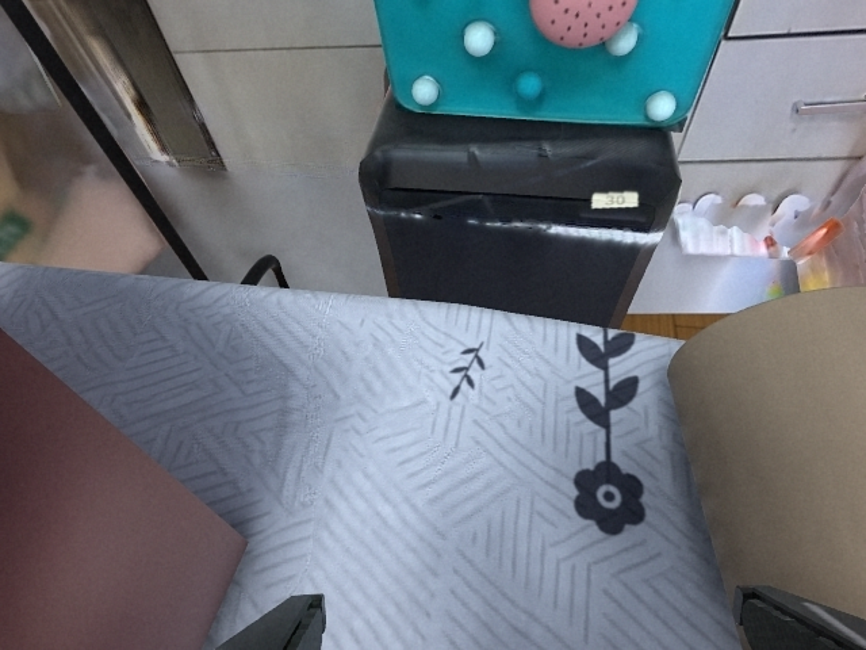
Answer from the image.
> Where is the spot at pixel [555, 505] left-right relative to the gripper fingers, and how far?
Right by 3.0 centimetres.
> how far is the spot at pixel [11, 569] away from the gripper tips
9.0 centimetres.
> What forward distance along the gripper's axis separates the fingertips from the spot at pixel [555, 505]?
10.9 centimetres.
> Forward gap along the approach axis between gripper tips and the spot at pixel [504, 474]?
11.8 centimetres.
